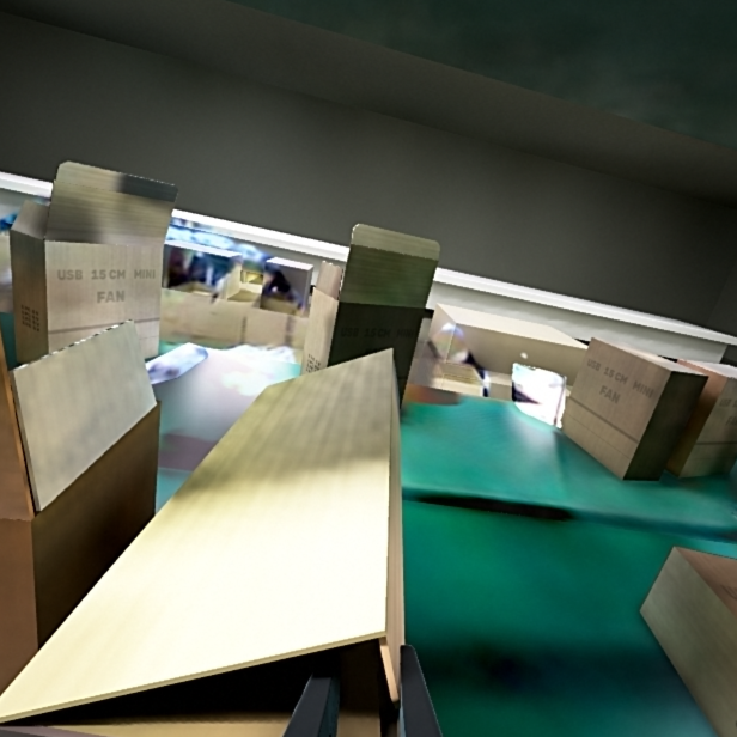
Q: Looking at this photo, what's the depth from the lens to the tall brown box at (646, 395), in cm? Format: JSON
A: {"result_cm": 67.8}
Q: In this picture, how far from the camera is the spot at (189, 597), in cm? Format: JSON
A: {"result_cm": 10.7}
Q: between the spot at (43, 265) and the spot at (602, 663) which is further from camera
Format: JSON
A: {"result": "spot at (43, 265)"}
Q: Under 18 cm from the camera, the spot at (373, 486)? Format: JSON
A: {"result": true}
